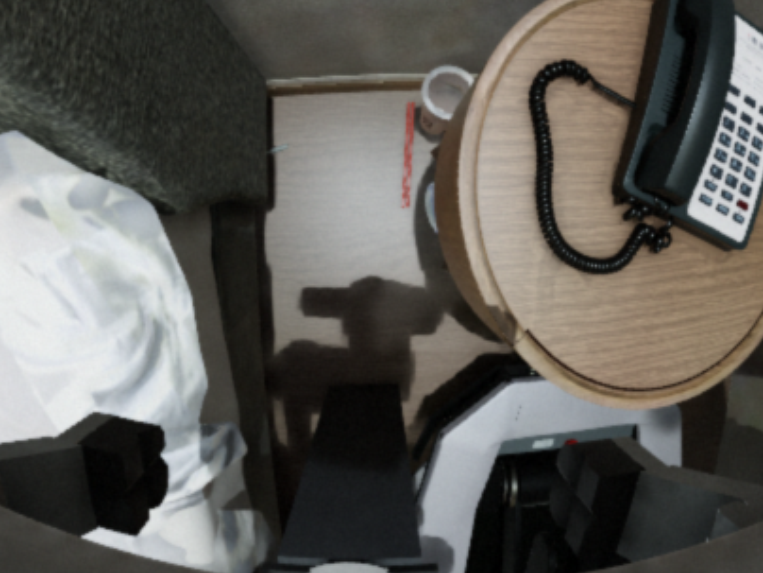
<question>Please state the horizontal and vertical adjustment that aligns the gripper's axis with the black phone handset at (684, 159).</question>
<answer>right by 9.2 inches, then up by 3.8 inches</answer>
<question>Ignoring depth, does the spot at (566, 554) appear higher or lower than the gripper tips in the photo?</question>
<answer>lower</answer>
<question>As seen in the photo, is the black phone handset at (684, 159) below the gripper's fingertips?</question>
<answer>no</answer>
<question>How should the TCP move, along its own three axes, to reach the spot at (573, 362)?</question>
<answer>right by 6.8 inches, then down by 2.6 inches, then forward by 10.8 inches</answer>
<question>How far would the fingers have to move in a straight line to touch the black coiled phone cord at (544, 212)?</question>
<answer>11.8 inches</answer>
